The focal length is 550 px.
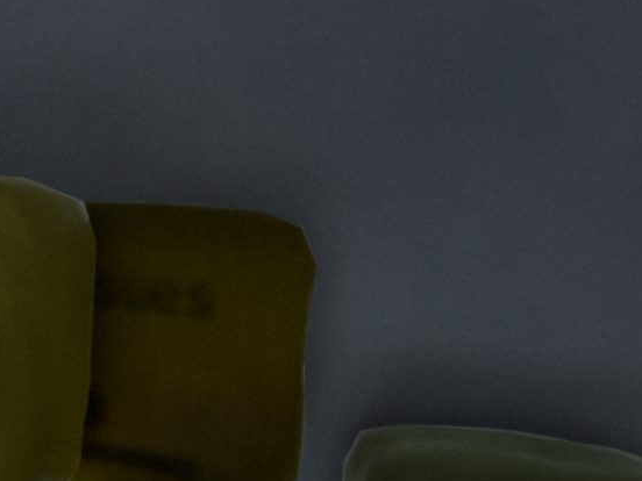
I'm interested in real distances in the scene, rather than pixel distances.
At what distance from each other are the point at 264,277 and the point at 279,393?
0.037m

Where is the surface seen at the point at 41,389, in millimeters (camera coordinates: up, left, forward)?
(-38, 69, 125)

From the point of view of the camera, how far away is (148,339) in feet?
0.565

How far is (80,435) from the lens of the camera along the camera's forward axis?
15.7 cm

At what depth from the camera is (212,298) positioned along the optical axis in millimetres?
173

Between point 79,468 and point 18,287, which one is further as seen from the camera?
point 79,468

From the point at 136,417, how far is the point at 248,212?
77 millimetres

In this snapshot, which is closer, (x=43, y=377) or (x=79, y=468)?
(x=43, y=377)

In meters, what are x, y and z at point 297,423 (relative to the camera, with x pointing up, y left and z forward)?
(-0.058, 0.010, 0.182)

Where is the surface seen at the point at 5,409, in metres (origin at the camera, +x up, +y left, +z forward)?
(-0.040, 0.072, 0.114)

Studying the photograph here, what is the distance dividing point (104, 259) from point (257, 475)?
0.274 feet

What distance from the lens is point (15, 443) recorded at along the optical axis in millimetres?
117

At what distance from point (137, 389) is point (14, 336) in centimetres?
6.5

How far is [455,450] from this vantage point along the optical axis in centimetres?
19.8

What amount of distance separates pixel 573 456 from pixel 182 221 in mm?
148

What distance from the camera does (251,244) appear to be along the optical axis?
0.174m

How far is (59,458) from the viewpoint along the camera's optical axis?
143 millimetres

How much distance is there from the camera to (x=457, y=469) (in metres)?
0.187

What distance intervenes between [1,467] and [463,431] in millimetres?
160

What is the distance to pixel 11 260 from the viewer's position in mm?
116
